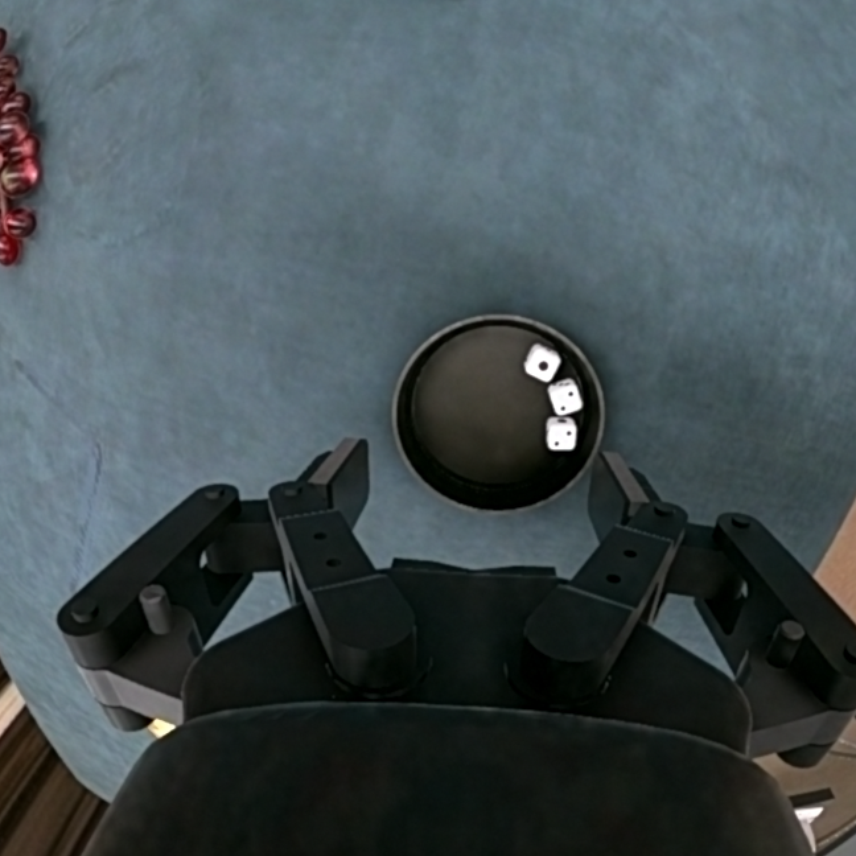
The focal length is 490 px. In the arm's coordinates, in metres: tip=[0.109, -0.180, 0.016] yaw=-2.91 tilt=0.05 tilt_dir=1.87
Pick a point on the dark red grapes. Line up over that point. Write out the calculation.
Dark red grapes: at (24, 176)
Spot straight below the gripper: (482, 417)
Gap right in the image ≈ -0.249 m
Gap up in the image ≈ 0.119 m
Image right, in the arm's axes = (cos(yaw), sin(yaw)) = (cos(-2.91), sin(-2.91)) = (-0.973, -0.230)
Image up, in the arm's axes = (-sin(yaw), cos(yaw)) = (0.230, -0.973)
Move = gap right × image right + gap up × image up = -0.249 × (-0.973, -0.230) + 0.119 × (0.230, -0.973) = (0.270, -0.059) m
Goal = tip + move = (0.109, -0.180) + (0.270, -0.059) = (0.379, -0.239) m
Length of the move = √(0.270² + (-0.059)²) = 0.276 m
Lined up before moving (within 0.02 m)? 0.276 ≥ 0.02, so no
